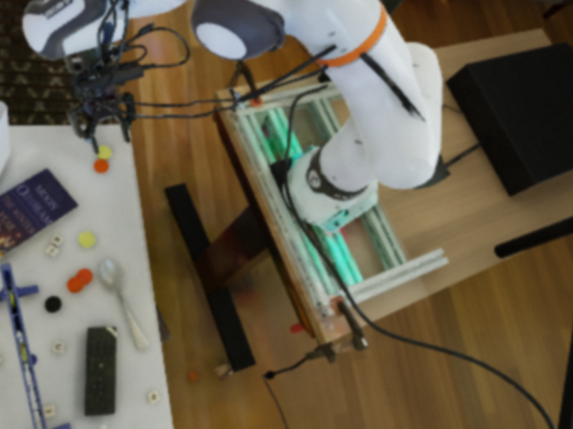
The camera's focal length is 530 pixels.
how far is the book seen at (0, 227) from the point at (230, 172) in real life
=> 106.6 cm
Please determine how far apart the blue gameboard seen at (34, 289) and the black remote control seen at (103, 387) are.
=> 23.0 cm
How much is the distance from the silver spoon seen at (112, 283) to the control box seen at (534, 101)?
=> 119.1 cm
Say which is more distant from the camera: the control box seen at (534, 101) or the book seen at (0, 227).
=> The control box
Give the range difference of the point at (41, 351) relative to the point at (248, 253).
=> -36.4 cm
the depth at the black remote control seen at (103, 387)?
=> 97.6 cm
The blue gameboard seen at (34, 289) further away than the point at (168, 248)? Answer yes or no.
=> No
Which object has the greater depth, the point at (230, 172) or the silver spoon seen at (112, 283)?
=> The point at (230, 172)
